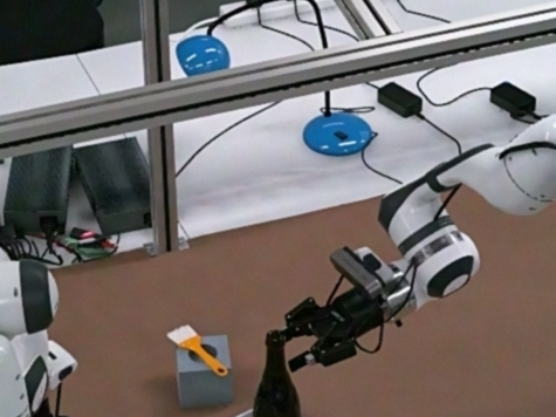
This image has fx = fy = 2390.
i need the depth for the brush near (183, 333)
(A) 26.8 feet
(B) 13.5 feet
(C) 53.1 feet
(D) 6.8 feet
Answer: (B) 13.5 feet
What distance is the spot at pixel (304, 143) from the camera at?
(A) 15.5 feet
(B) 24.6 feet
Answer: (A) 15.5 feet
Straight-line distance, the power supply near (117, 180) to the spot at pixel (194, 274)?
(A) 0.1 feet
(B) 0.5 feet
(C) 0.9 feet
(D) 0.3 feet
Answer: (C) 0.9 feet
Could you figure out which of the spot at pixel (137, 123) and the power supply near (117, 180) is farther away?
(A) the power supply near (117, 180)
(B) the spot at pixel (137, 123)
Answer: (A) the power supply near (117, 180)
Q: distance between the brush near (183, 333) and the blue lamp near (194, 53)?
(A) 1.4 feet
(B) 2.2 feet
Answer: (B) 2.2 feet
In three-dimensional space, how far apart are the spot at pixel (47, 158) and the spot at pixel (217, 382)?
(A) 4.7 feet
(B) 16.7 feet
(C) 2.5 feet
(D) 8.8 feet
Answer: (C) 2.5 feet
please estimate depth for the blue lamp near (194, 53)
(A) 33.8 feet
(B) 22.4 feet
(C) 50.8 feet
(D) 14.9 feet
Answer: (D) 14.9 feet
